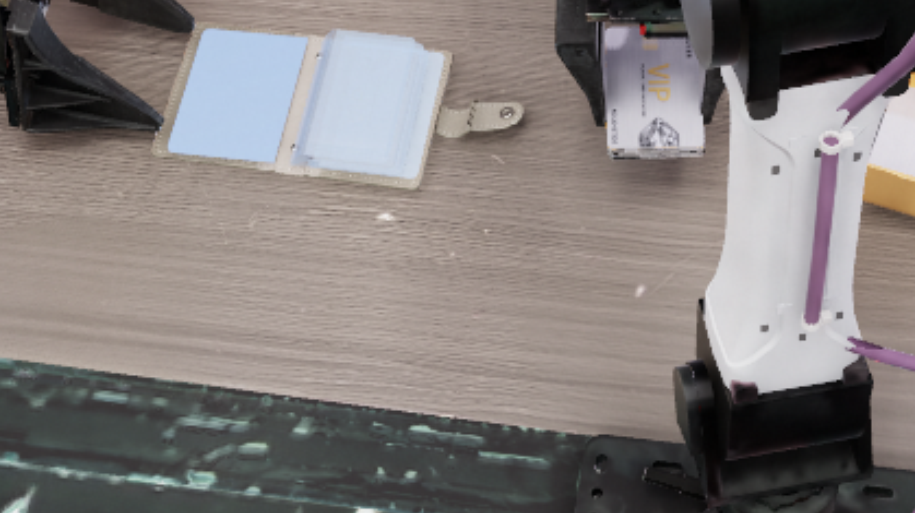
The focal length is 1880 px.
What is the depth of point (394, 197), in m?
1.11
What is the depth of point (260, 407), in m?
1.04
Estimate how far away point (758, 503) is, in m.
0.91
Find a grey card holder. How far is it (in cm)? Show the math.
Location: (241, 84)
Edges: (175, 83), (506, 126)
Apparent size = sqrt((506 - 175)**2 + (126 - 83)**2) = 334 px
Physical size ~ 20.9 cm
Depth = focal length * physical size / apparent size = 1880 * 20.9 / 334 = 117.6 cm
